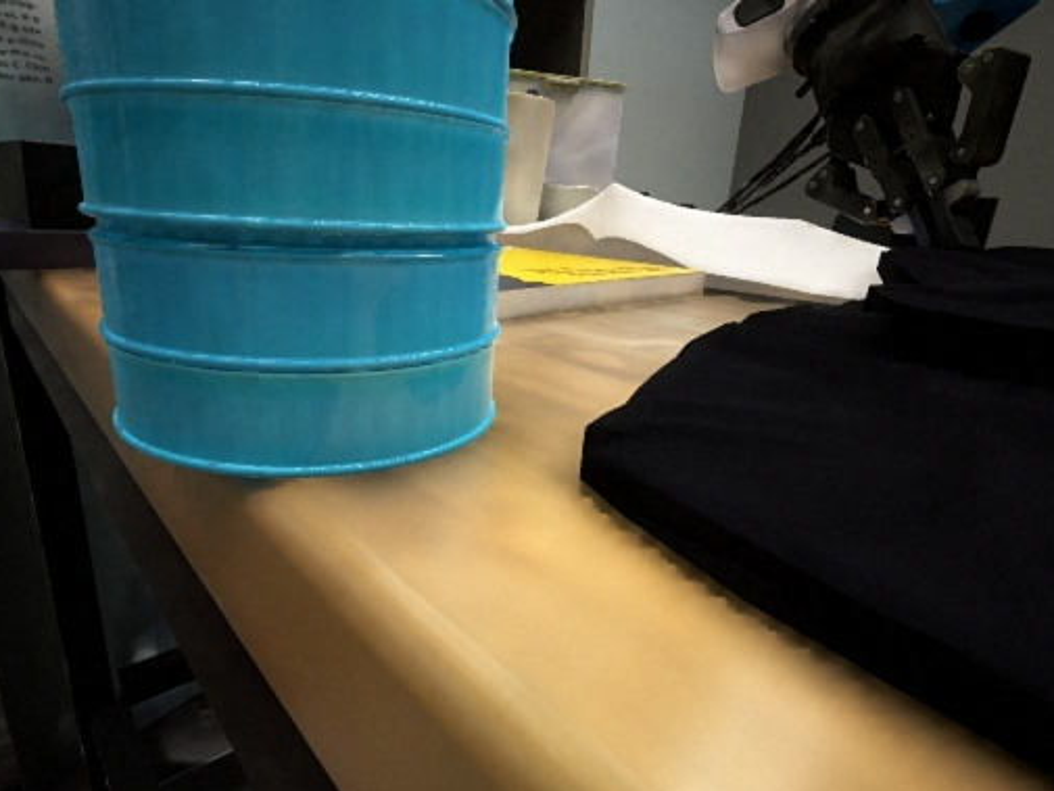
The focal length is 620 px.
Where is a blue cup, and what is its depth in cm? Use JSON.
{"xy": [297, 153], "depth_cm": 8.0}
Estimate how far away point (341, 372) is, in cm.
9.1
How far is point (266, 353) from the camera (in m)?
0.088
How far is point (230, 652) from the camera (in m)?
0.163
